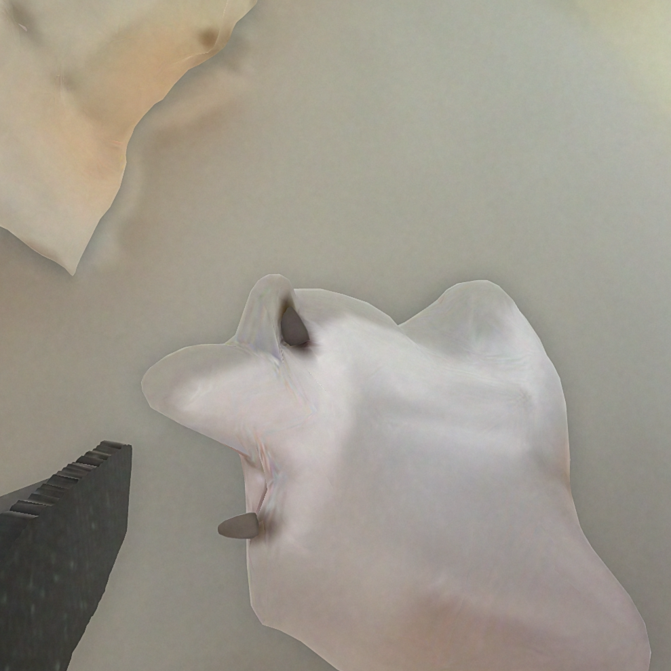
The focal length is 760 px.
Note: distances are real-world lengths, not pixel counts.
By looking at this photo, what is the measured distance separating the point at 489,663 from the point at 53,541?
4.6cm

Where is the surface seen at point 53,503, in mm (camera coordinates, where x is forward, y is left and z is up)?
(72, 27, -16)

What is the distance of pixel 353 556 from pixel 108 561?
1.14 inches

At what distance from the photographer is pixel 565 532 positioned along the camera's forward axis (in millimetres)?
81

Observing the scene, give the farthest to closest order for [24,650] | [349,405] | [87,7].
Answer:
1. [87,7]
2. [349,405]
3. [24,650]

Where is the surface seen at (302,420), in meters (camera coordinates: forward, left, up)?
(0.083, 0.004, -0.009)

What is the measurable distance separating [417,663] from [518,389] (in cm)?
3.3

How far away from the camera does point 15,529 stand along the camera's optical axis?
64 mm

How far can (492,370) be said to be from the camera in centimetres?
10.0

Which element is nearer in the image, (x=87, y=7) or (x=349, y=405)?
(x=349, y=405)

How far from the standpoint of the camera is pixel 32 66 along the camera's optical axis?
13.4cm

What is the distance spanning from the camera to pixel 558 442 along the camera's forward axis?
0.09 m

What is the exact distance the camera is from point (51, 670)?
7.0 centimetres

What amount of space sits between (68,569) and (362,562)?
0.100 ft

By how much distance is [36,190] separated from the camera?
13.2 centimetres

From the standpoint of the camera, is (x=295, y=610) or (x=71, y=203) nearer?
(x=295, y=610)

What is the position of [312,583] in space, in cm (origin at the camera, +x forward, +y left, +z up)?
(8.2, 0.3, -2.7)

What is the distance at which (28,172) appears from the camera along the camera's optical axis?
13.1cm

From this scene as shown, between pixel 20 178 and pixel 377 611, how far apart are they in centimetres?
9.5

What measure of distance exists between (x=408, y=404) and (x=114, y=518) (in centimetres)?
3.8

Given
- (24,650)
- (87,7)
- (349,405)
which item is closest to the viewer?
(24,650)

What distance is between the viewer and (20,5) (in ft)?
0.43

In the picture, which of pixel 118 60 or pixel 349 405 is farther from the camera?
pixel 118 60
